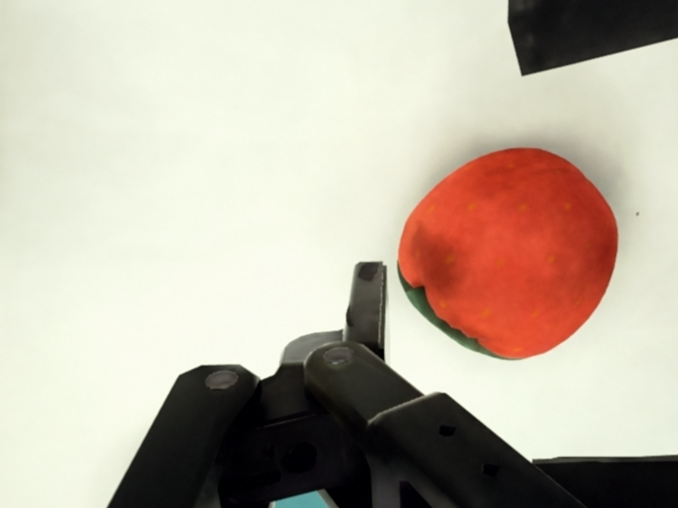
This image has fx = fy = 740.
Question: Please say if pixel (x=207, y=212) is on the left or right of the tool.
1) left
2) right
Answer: 1

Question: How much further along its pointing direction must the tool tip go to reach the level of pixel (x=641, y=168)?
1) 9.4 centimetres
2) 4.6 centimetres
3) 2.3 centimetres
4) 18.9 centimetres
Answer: 2

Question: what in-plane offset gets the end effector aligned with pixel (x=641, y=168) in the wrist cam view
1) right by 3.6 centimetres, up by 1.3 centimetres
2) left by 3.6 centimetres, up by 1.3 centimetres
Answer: 1

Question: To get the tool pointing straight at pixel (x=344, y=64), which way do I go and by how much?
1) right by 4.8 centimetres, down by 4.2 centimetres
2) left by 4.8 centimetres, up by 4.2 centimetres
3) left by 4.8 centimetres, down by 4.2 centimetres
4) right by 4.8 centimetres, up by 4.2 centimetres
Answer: 2

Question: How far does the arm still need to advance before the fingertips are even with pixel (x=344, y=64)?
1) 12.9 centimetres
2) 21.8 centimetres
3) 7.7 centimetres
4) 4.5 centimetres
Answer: 4

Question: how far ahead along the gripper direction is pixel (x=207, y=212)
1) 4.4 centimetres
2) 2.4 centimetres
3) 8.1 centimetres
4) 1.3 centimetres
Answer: 1

